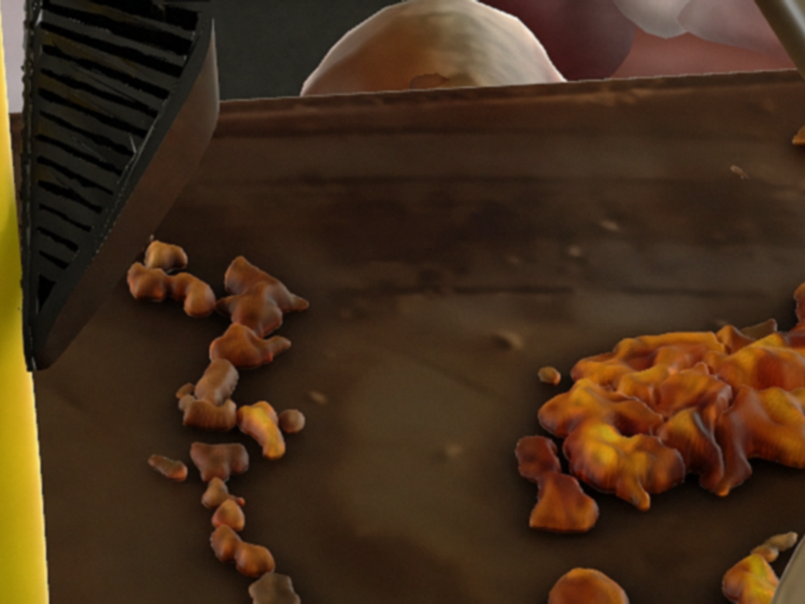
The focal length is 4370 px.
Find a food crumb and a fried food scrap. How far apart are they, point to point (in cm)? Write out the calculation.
Food crumb: at (210, 417), depth: about 94.3 cm
Fried food scrap: at (748, 422), depth: about 94.3 cm
Offset in the image plane: about 11.6 cm
Depth offset = 94.3 - 94.3 = 0.0 cm
Total distance = sqrt(offset in the image plane^2 + depth offset^2) = sqrt(11.6^2 + 0.0^2) = 11.6 cm
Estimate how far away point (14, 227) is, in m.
0.613
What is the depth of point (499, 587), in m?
0.908
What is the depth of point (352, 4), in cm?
157.6
